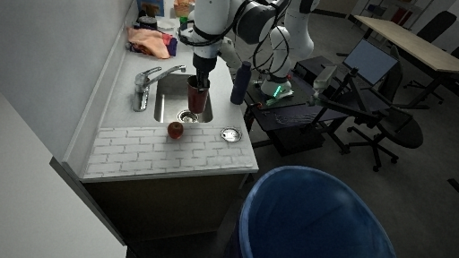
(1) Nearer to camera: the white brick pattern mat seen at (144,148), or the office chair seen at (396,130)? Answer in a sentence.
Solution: Looking at the white brick pattern mat and the office chair seen at (396,130), what sits nearer the lens is the white brick pattern mat.
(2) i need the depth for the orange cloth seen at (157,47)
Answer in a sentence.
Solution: The orange cloth seen at (157,47) sits 116.0cm from the camera.
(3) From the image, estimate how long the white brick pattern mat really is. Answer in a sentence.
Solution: The estimate for the length of the white brick pattern mat is 58.0cm.
